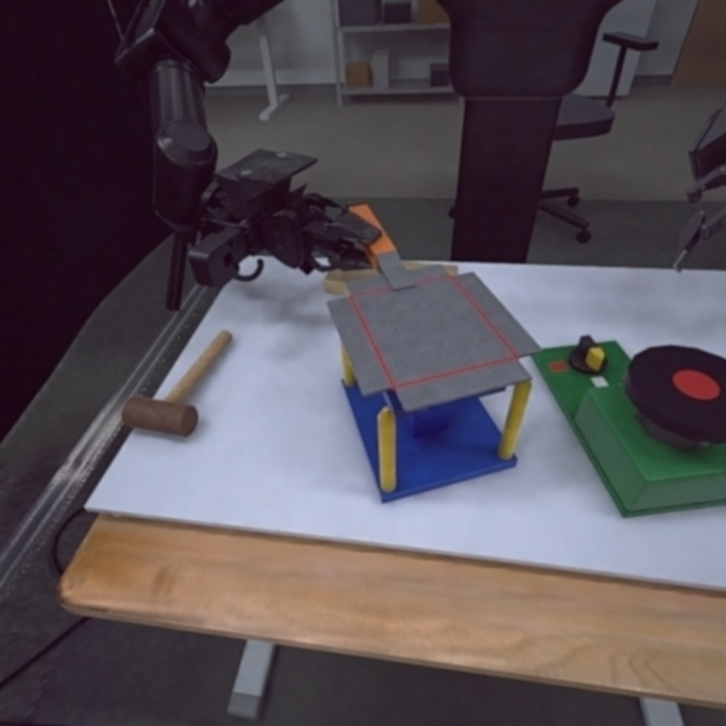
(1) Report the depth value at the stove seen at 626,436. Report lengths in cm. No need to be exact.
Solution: 41 cm
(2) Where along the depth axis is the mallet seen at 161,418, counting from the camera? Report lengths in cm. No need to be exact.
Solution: 50 cm
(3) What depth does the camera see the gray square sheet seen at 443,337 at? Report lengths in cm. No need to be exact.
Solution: 41 cm
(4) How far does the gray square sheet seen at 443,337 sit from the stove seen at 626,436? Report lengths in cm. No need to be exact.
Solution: 19 cm
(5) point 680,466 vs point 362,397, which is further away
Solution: Point 362,397
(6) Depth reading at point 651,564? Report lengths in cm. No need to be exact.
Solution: 39 cm
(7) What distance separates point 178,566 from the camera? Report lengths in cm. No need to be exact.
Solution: 43 cm
